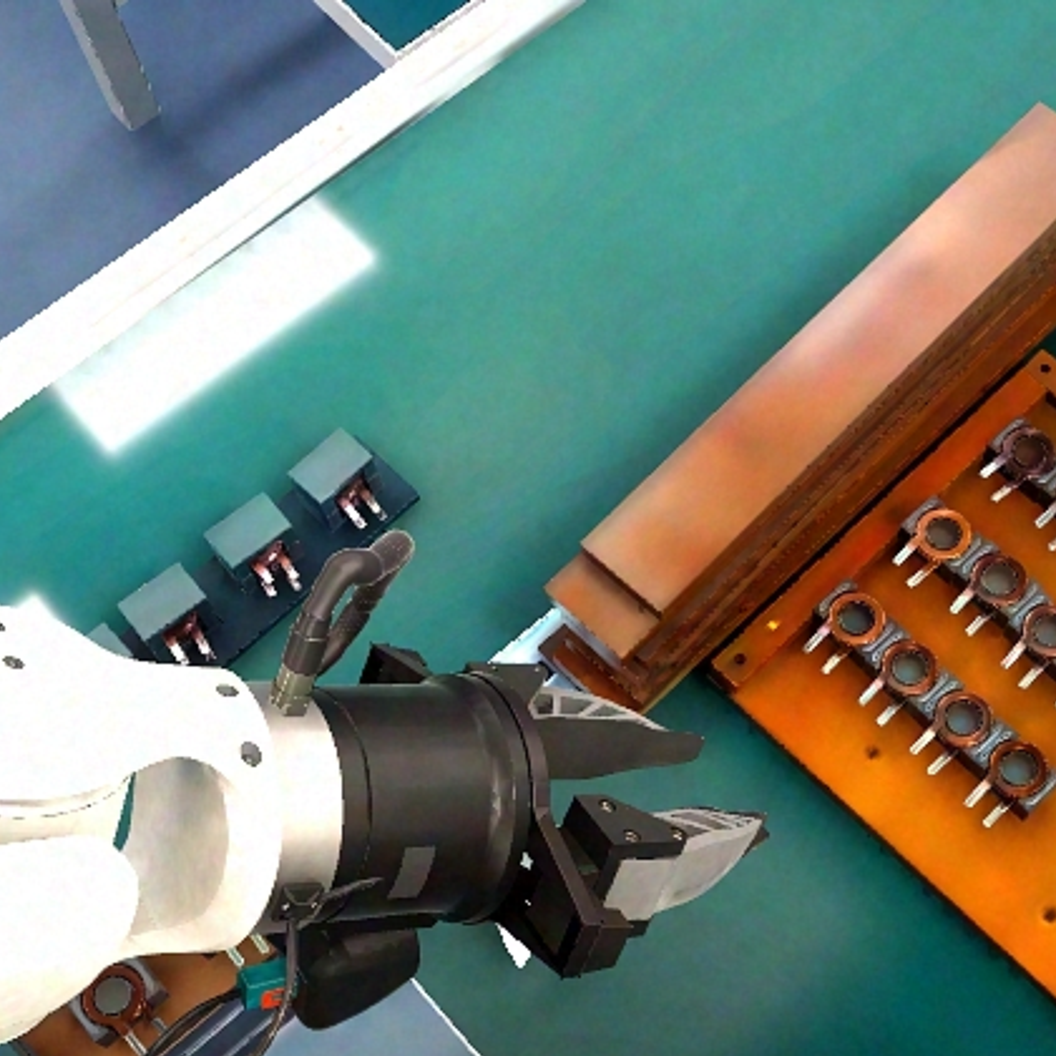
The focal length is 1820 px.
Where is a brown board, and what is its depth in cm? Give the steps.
Position in the image: (685, 496)
Edge pixels: (812, 317), (889, 394)
Apparent span = √((889 - 812)² + (394 - 317)²) = 109 px
True span ≈ 4.9 cm
Distance from the camera = focal length · true span / apparent span = 1820 · 4.9 / 109 = 81.8 cm
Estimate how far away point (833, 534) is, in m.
0.83
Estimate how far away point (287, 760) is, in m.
0.50
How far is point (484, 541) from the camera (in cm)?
85.1
